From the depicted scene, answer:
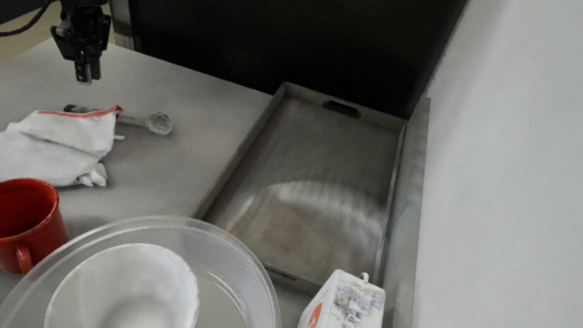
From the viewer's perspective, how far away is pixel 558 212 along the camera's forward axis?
0.202m

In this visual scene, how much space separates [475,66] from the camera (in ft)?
1.525

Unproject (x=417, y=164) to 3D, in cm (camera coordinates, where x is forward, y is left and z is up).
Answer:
(55.5, -18.5, -0.1)

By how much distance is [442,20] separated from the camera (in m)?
0.669

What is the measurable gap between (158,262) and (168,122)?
0.300 m

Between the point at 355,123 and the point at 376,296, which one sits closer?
the point at 376,296

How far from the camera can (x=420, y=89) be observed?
2.503ft

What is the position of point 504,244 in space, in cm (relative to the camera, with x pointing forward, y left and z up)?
(24.8, -14.0, -5.3)

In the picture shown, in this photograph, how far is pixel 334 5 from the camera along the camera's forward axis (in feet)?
2.336

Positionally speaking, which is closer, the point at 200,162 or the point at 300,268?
the point at 300,268

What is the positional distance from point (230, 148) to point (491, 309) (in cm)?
50.1

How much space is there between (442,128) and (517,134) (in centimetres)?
24.8

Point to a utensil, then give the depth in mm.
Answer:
[158, 117], 661 mm

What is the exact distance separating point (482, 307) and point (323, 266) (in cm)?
28.4

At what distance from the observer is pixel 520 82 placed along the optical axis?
0.312 meters

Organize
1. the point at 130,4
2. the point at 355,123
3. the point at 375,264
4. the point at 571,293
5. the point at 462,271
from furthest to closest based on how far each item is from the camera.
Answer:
the point at 130,4 → the point at 355,123 → the point at 375,264 → the point at 462,271 → the point at 571,293

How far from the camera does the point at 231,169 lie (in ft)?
1.985

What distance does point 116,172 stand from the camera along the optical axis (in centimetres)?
58.5
